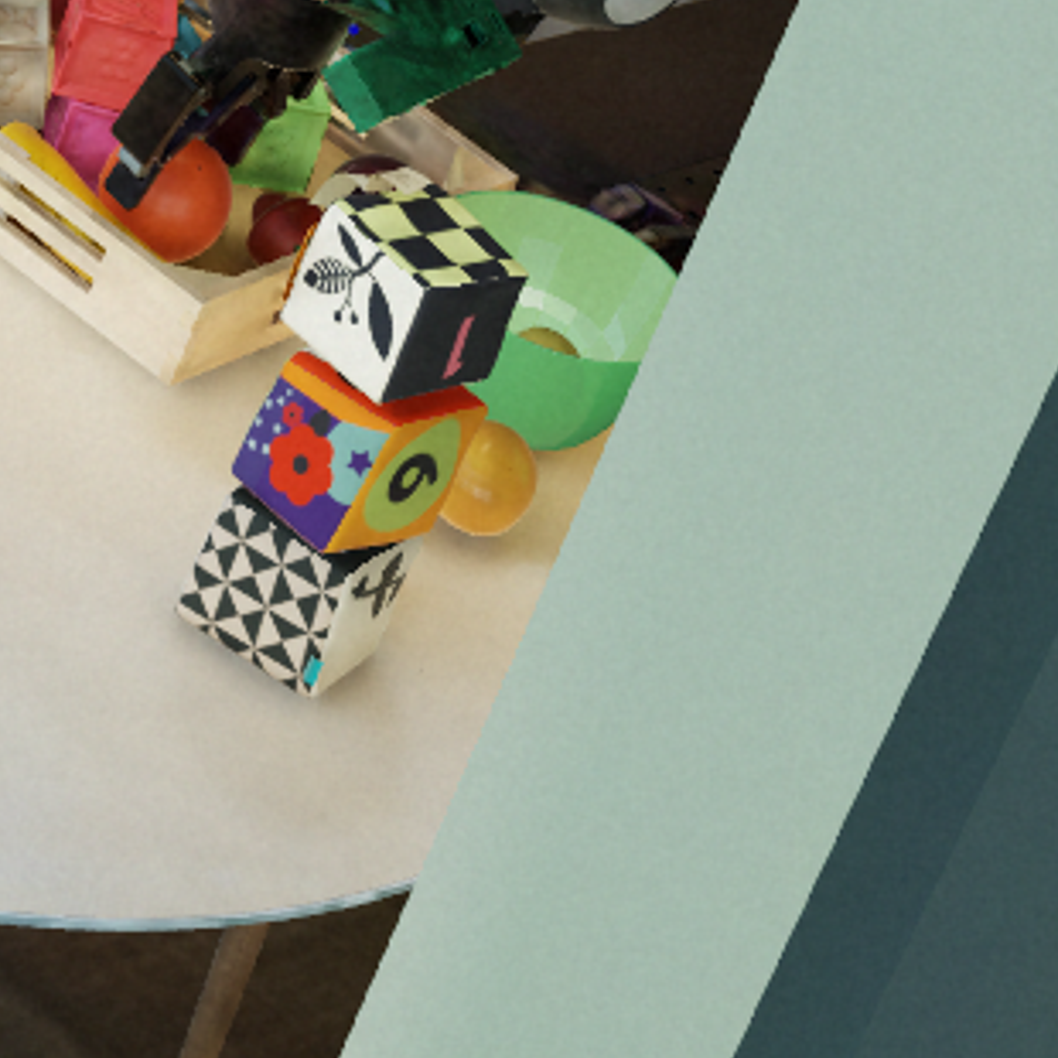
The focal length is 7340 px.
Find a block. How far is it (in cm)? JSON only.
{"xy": [418, 271], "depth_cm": 351.9}
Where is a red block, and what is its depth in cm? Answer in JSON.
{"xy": [90, 46], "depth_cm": 390.1}
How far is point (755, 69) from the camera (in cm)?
437.8
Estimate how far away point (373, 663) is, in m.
3.682
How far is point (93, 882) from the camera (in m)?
3.458
